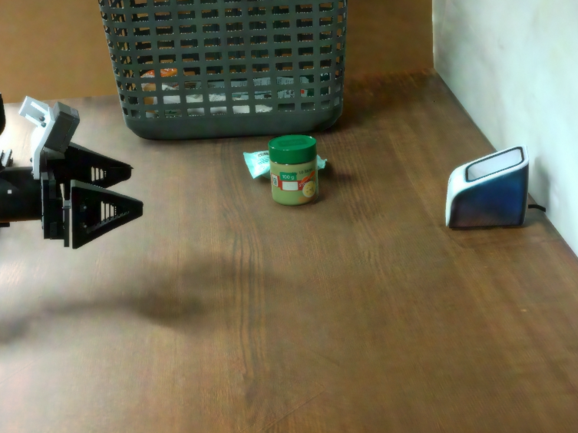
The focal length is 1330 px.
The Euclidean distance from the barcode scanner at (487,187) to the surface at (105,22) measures 0.70m.
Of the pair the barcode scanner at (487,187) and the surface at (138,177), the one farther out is the surface at (138,177).
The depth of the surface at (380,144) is 2.07m.
